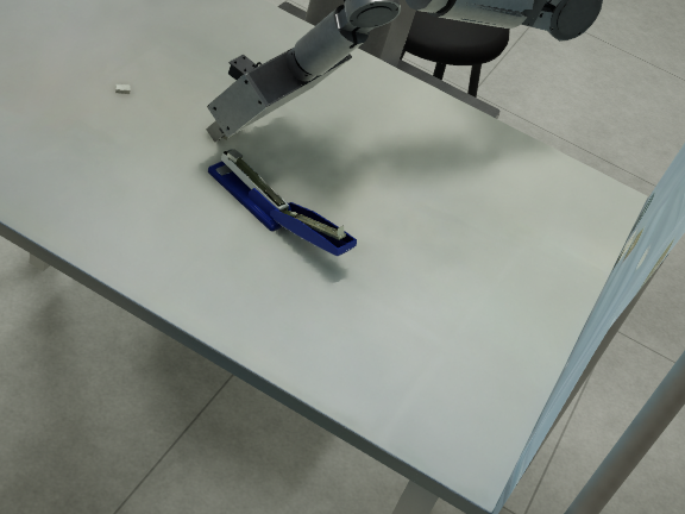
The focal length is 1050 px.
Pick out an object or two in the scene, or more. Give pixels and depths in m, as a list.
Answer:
- blue stapler (239,173): 1.249 m

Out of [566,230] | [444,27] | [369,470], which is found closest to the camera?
[566,230]

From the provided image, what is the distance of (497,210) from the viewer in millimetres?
1366

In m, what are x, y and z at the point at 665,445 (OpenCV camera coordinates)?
(0.658, 0.384, 2.169)

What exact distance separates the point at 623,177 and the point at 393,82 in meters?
1.456

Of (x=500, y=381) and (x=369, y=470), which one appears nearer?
(x=500, y=381)

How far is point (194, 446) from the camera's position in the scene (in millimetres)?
1880

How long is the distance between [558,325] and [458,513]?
2.574 ft

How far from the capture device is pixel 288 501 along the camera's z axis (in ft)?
6.069

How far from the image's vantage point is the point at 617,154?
2879 millimetres

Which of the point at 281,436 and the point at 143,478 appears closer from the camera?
the point at 143,478

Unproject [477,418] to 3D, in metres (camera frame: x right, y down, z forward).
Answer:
(0.142, 0.169, 1.110)

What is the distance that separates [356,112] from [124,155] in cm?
34.2

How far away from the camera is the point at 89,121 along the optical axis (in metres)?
1.289

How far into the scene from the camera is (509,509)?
6.423 ft

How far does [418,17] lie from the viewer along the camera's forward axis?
7.255ft

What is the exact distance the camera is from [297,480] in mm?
1886

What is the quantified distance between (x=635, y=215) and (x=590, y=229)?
0.282ft
